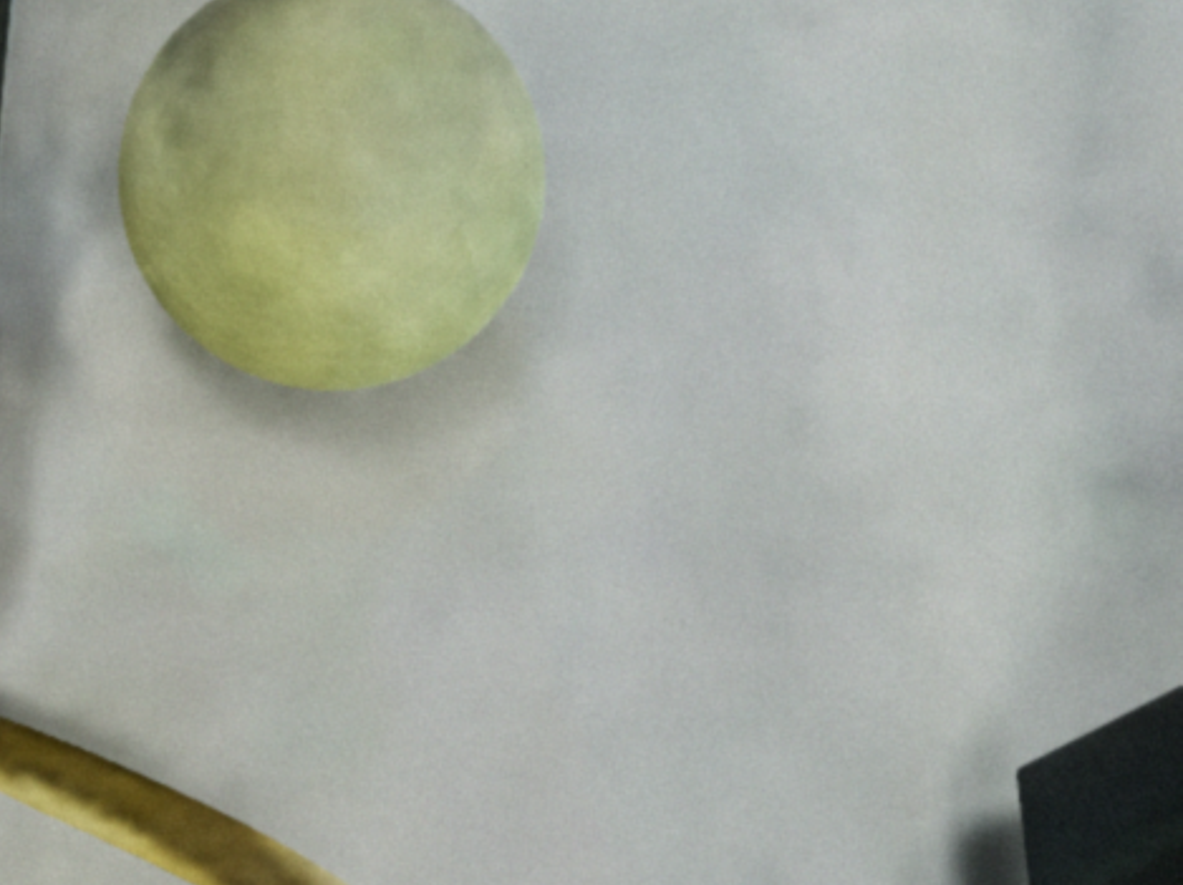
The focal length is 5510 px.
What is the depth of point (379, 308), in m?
0.810
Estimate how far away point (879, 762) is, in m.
0.823
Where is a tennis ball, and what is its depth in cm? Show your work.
Location: (351, 245)
Edges: (118, 176), (544, 176)
Apparent size = 544 − 118 = 426 px
Real size ≈ 6.4 cm
Depth = focal length × real size ÷ apparent size = 5510 × 6.4 ÷ 426 = 82.8 cm
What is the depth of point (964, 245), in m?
0.870
